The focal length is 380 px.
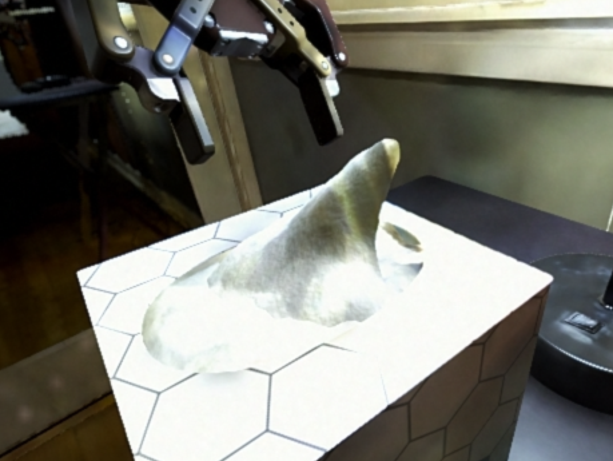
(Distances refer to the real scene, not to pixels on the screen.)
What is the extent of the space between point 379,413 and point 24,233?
1035 millimetres

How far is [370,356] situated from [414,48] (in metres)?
0.552

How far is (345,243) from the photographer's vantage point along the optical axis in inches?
4.66

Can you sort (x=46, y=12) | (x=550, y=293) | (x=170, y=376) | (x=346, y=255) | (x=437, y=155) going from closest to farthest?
(x=170, y=376) < (x=346, y=255) < (x=550, y=293) < (x=437, y=155) < (x=46, y=12)

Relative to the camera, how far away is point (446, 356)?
0.083 meters

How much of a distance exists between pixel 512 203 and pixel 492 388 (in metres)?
0.350

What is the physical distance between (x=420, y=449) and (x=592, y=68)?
1.460ft

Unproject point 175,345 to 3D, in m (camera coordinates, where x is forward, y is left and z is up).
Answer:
(0.113, 0.035, -0.033)

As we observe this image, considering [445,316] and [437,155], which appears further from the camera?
[437,155]

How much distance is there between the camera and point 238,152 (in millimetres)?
1090

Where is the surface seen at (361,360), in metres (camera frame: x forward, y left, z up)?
(0.087, -0.014, -0.031)

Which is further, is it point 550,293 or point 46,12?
point 46,12

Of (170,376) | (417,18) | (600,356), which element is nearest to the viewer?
(170,376)

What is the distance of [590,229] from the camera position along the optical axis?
33.0 cm

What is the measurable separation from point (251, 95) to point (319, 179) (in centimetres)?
28.2

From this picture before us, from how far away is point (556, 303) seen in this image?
0.704ft

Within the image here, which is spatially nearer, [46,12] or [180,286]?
[180,286]

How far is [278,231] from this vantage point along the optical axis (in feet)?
0.460

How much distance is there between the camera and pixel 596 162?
407 millimetres

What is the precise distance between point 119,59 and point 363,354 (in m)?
0.173

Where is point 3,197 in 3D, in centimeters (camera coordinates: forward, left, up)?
(88.7, 58.5, 5.8)

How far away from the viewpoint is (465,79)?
0.512m

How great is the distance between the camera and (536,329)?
0.107 meters
